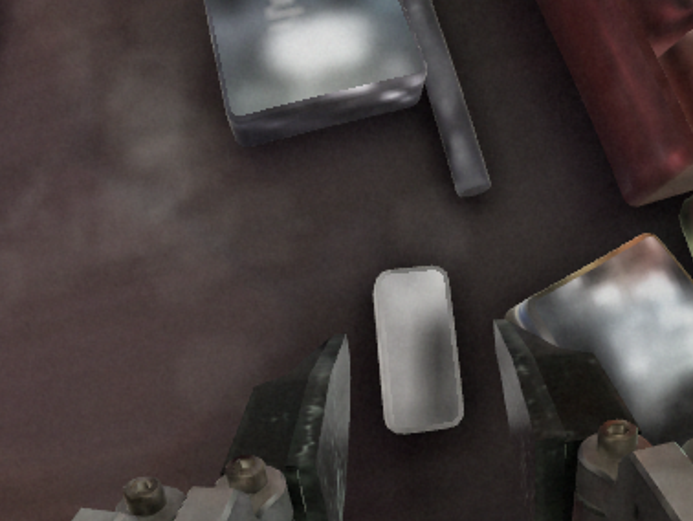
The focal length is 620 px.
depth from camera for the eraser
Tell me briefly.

Close to 15.1 centimeters.

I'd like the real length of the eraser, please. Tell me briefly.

close to 4.1 centimeters

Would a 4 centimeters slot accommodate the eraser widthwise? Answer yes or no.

yes

